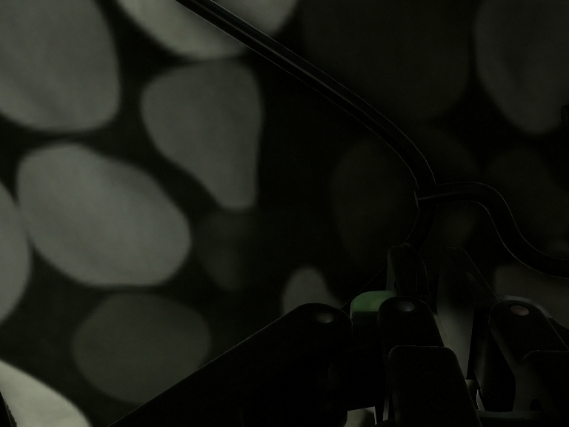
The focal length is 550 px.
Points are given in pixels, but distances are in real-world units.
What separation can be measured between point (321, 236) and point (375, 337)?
0.211 ft

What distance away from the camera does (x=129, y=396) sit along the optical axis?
20.0 centimetres

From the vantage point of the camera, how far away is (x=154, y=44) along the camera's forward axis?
15.4 centimetres

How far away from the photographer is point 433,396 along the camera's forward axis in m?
0.084

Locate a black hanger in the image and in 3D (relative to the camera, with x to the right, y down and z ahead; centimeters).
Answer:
(427,186), at (4.3, -0.8, 16.4)

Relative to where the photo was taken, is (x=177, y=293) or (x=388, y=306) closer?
(x=388, y=306)

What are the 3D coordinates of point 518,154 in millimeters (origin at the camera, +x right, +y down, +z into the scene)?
(74, -19, 169)

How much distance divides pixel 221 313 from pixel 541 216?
111 millimetres

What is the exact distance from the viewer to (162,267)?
0.584 feet

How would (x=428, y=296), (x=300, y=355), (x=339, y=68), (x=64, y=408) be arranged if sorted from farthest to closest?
(x=64, y=408), (x=339, y=68), (x=428, y=296), (x=300, y=355)

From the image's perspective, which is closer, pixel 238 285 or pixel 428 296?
pixel 428 296

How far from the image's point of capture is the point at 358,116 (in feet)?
0.524

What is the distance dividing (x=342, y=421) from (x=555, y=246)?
4.00 inches

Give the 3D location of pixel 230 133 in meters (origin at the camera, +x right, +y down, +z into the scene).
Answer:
(-0.016, -0.024, 0.165)

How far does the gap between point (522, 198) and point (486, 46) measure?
0.164ft

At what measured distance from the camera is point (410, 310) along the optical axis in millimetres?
118

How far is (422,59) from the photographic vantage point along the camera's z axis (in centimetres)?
15.6

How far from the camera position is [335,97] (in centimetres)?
15.8
